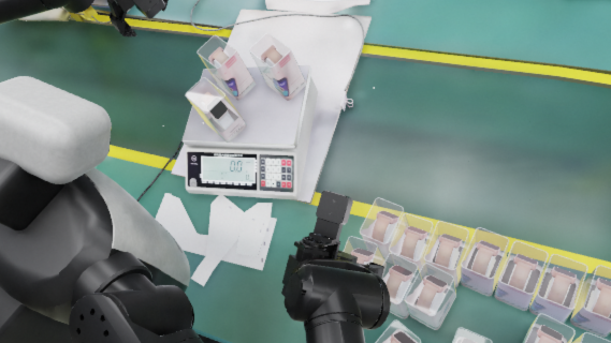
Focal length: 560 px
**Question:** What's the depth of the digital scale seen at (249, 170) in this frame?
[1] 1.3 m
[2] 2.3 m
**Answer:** [1] 1.3 m

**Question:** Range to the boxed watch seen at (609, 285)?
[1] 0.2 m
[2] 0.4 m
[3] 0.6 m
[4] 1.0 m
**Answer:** [4] 1.0 m

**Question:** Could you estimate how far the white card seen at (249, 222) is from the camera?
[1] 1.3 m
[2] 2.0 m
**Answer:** [1] 1.3 m

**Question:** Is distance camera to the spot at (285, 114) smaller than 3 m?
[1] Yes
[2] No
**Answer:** [1] Yes

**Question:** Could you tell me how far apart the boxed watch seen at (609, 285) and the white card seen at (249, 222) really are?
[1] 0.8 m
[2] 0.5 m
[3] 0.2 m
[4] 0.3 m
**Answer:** [1] 0.8 m

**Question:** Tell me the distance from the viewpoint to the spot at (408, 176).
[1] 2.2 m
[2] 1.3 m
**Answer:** [2] 1.3 m

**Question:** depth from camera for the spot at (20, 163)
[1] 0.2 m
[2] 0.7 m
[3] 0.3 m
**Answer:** [2] 0.7 m

